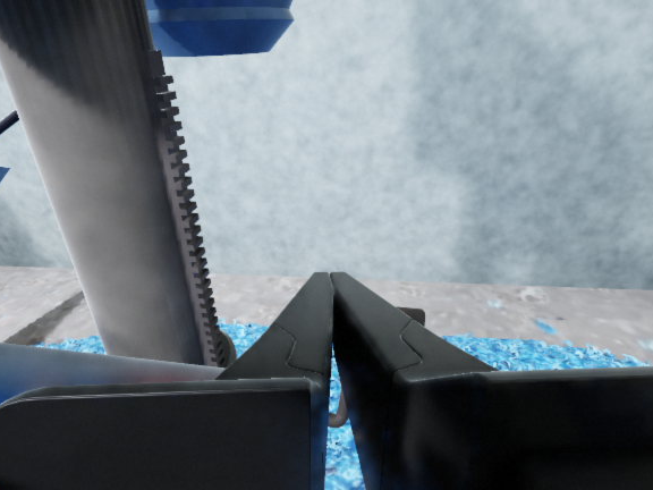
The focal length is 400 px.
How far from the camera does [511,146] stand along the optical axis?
1.17 m

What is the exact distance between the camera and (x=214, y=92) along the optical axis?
1165 millimetres

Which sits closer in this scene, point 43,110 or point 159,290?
point 43,110

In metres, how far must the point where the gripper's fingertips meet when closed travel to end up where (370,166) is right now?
1.15

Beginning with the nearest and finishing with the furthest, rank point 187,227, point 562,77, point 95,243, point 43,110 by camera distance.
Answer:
1. point 43,110
2. point 95,243
3. point 187,227
4. point 562,77

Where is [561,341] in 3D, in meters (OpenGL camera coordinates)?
(0.650, -0.268, -1.127)

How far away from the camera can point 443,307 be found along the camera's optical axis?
1.27 metres

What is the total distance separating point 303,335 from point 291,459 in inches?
1.28

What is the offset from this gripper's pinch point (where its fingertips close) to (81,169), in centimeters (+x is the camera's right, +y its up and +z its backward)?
(-15.6, 6.0, -13.9)

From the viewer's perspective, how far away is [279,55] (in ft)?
3.62

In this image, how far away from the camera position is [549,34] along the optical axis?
1.03 m

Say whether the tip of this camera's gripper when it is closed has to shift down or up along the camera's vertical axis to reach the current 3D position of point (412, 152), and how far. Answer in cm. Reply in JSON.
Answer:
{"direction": "up", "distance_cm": 28.7}

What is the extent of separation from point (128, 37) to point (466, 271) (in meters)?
1.29

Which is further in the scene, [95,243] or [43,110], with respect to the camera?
[95,243]

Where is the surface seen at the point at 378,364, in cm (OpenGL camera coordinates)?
(0.8, -1.9, -6.4)

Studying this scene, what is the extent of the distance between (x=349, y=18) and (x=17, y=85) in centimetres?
98.9

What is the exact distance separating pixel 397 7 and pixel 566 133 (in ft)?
1.90

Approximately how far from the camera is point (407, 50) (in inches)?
42.24

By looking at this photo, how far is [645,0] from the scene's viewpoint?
0.98 metres

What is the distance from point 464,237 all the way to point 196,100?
93.5 cm

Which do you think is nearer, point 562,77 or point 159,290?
point 159,290

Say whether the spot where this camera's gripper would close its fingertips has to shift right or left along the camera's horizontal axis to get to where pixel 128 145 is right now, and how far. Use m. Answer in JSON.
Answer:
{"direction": "left", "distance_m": 0.128}

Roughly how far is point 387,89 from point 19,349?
3.833 feet

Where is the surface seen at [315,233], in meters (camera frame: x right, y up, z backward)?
(-0.038, 0.040, -1.352)

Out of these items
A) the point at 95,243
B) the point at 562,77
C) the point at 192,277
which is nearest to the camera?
the point at 95,243

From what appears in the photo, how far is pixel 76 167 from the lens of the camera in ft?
0.81

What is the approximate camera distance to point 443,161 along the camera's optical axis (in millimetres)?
1202
